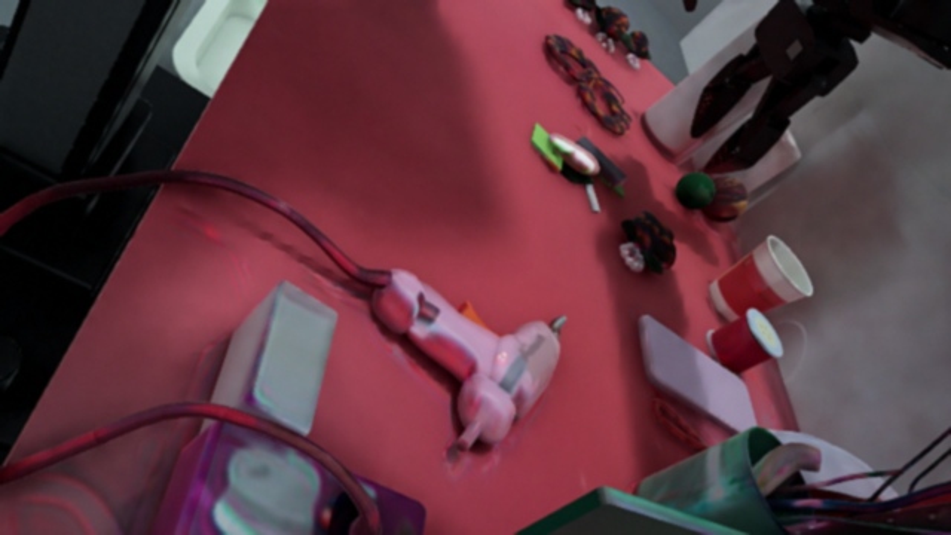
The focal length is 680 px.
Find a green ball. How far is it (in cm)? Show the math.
Pixel: (688, 193)
Edge pixels: (674, 190), (714, 190)
Apparent size = 714 - 674 = 40 px
True size: about 4.5 cm
Depth = focal length * true size / apparent size = 680 * 4.5 / 40 = 76.5 cm
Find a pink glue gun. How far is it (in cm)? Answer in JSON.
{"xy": [491, 372], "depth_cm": 38.5}
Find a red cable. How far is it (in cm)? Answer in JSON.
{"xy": [312, 451], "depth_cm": 21.8}
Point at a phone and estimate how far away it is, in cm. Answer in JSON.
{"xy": [682, 360], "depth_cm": 57.5}
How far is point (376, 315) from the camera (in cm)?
37.7
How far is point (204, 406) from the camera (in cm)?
22.4
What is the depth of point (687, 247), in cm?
75.1
